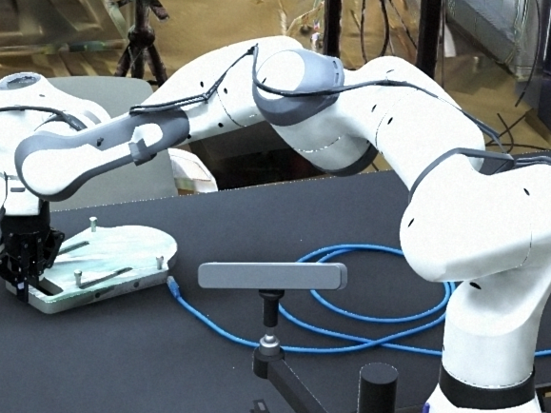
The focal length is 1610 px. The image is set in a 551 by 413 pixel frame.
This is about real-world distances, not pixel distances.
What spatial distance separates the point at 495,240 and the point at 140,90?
1348 millimetres

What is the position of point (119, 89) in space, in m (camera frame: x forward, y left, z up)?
(3.019, 0.293, 0.219)

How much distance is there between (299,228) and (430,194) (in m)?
0.862

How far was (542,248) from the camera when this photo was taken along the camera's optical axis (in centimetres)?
184.1

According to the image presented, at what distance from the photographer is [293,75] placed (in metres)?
1.984

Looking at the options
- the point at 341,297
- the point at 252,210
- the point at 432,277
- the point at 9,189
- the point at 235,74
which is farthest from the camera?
the point at 252,210

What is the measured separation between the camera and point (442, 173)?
6.057ft

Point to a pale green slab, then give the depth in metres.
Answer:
(94, 257), 2.515 metres

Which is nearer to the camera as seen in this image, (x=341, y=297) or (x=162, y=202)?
(x=341, y=297)

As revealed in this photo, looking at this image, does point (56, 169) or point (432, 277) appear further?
point (56, 169)

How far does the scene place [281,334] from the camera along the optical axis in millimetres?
2377

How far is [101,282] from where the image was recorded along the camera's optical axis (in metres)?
2.459

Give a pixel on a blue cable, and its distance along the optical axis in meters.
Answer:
[291,349], 2.317 meters

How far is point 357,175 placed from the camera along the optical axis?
2852mm

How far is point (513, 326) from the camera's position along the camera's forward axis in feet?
6.152

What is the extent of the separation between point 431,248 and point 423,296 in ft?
2.327

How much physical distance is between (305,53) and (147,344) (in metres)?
0.562

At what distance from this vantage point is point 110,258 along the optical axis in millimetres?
2514

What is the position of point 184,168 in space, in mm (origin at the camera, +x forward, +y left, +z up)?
(3004, 171, 70)
